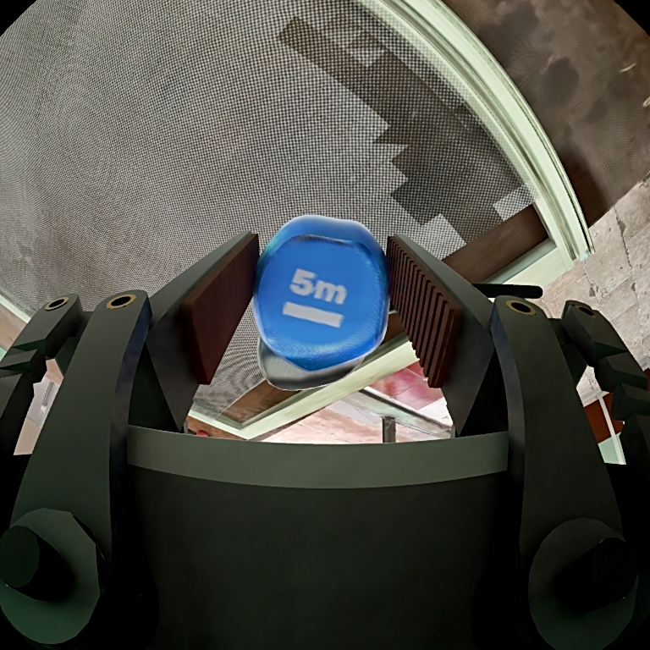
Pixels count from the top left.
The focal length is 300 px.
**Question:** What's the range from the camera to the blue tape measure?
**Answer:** 11 cm

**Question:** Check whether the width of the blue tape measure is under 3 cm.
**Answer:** no

